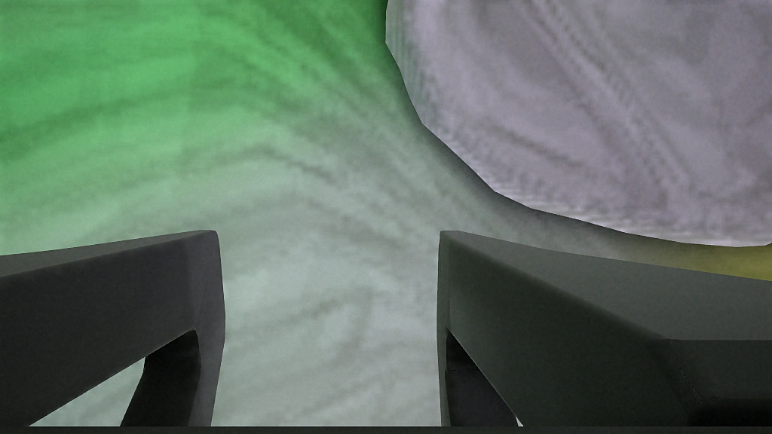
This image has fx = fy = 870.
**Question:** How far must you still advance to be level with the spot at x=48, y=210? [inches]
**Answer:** 2.3

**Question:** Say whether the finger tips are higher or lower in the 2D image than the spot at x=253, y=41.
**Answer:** lower

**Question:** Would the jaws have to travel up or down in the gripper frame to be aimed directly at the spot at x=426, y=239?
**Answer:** down

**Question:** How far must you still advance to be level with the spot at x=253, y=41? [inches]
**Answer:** 3.7

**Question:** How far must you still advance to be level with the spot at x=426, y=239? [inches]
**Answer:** 3.4

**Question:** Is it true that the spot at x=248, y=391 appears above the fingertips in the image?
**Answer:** no

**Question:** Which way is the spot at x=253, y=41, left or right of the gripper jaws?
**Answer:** left

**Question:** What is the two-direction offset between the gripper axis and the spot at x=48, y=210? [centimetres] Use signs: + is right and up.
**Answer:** -5.8, -1.6

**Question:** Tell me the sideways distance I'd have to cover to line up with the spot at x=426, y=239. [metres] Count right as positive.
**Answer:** 0.016

